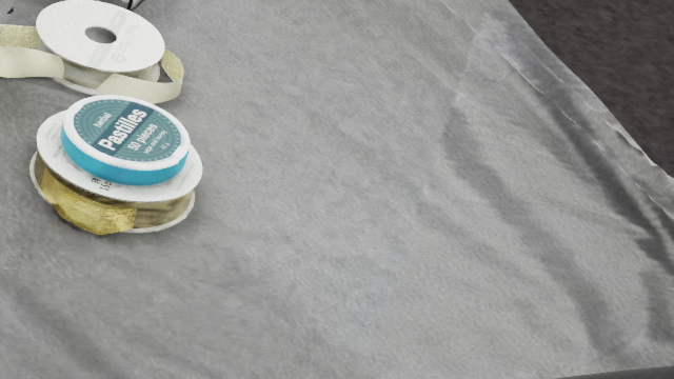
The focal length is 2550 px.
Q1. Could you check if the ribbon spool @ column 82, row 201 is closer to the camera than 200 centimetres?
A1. yes

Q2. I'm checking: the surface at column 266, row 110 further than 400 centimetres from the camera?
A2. no

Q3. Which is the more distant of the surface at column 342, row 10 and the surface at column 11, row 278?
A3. surface at column 342, row 10

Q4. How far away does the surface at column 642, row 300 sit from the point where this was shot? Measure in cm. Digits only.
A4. 155

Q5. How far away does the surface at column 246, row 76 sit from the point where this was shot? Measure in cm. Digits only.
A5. 165

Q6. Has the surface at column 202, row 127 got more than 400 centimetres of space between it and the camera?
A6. no

